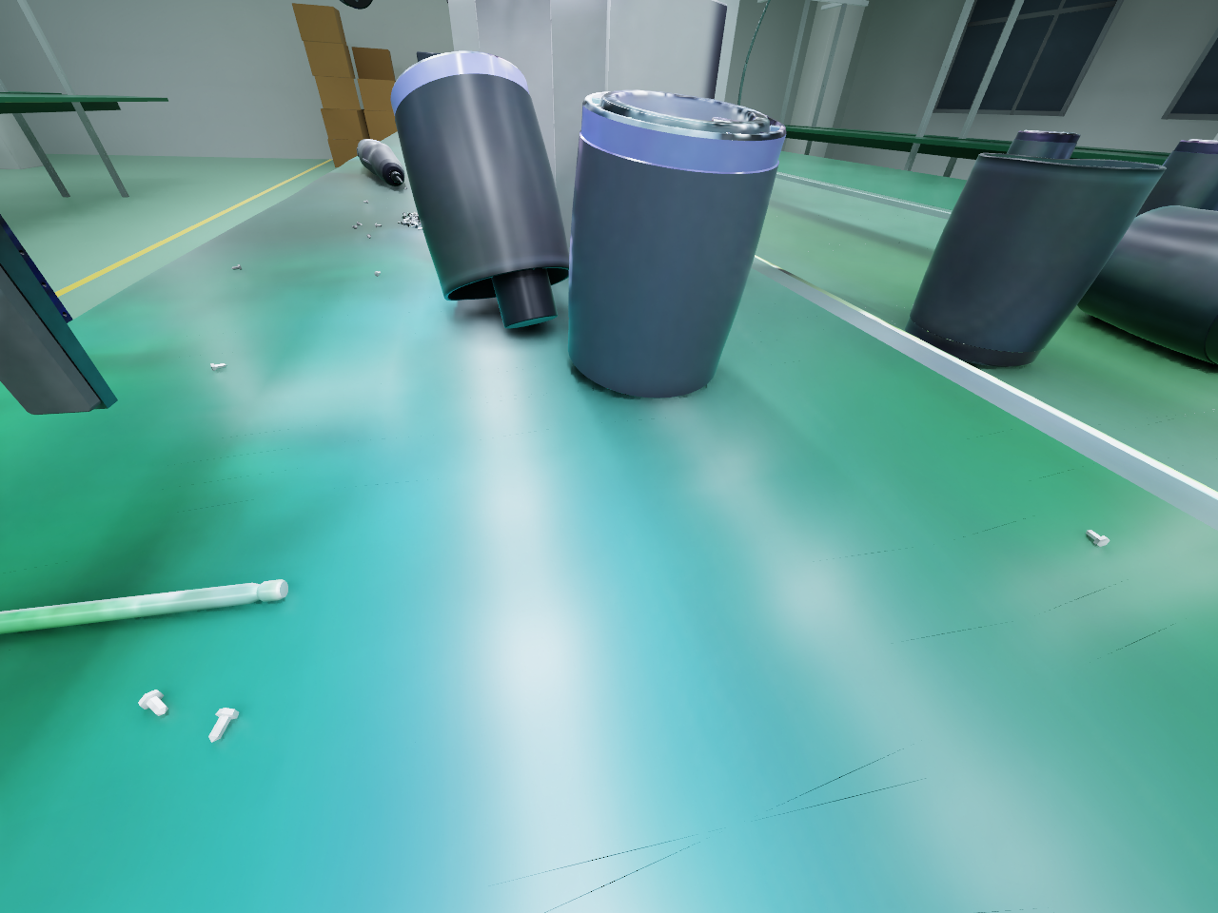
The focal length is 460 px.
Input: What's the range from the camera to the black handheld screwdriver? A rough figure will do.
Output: approximately 66 centimeters
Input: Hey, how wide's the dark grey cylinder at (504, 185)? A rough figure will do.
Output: approximately 7 centimeters
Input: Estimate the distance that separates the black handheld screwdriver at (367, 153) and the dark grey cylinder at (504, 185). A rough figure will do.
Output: approximately 64 centimeters
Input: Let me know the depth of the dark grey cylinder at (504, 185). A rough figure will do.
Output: approximately 20 centimeters
